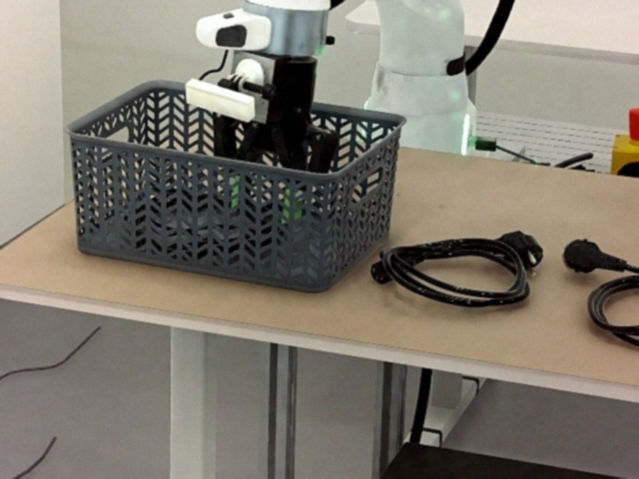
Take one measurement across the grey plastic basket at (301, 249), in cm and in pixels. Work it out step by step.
Real span ~ 33.8 cm
Edges: (72, 162), (392, 209)
Apparent span = sqrt((392 - 72)**2 + (209 - 162)**2) = 323 px
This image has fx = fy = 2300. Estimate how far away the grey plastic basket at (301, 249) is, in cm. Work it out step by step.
Depth = focal length * real span / apparent span = 2300 * 33.8 / 323 = 240.7 cm
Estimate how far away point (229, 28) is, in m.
2.30
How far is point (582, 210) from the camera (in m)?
2.57
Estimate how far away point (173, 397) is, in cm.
261.1
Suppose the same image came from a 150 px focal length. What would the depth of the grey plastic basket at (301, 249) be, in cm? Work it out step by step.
Depth = focal length * real span / apparent span = 150 * 33.8 / 323 = 15.7 cm
